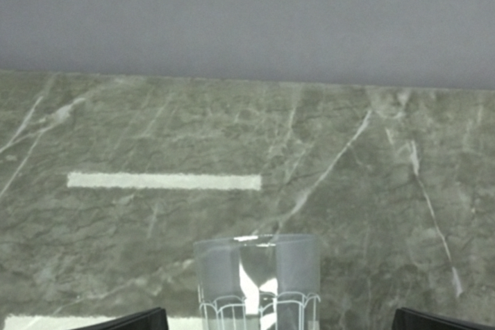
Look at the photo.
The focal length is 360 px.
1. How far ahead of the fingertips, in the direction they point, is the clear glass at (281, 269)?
2.4 in.
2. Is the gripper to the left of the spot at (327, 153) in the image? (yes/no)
Yes.
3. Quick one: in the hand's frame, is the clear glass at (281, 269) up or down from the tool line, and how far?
1.7 in down.
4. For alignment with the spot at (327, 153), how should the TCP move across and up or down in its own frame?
2.0 in right and 1.4 in down.
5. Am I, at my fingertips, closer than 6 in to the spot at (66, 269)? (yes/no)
No.
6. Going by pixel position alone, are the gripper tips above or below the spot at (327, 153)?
Below.
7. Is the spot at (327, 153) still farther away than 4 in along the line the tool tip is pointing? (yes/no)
Yes.
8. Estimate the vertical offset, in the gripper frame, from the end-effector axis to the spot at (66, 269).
3.7 in down.
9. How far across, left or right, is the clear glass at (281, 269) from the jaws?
0.2 in right.
